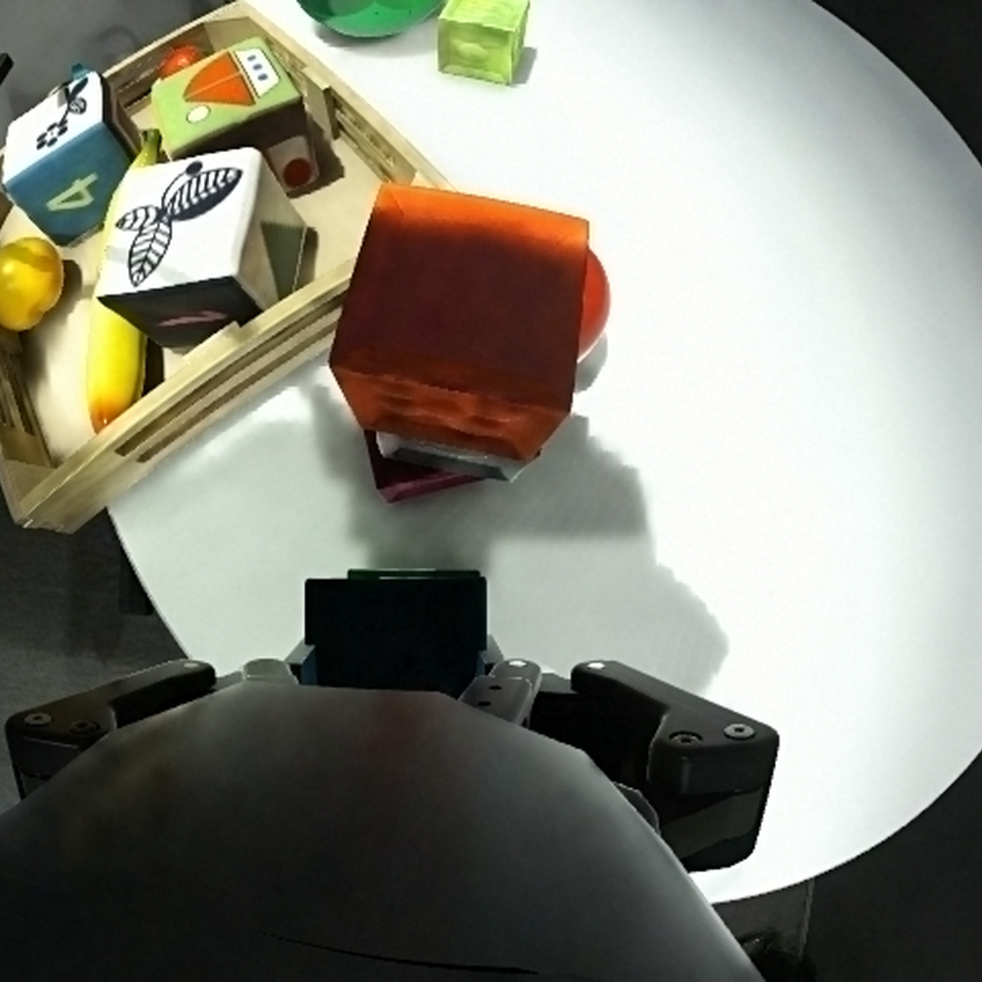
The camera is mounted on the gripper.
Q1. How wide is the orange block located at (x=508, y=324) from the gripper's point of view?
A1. about 54 millimetres

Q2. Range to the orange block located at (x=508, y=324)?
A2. about 118 millimetres

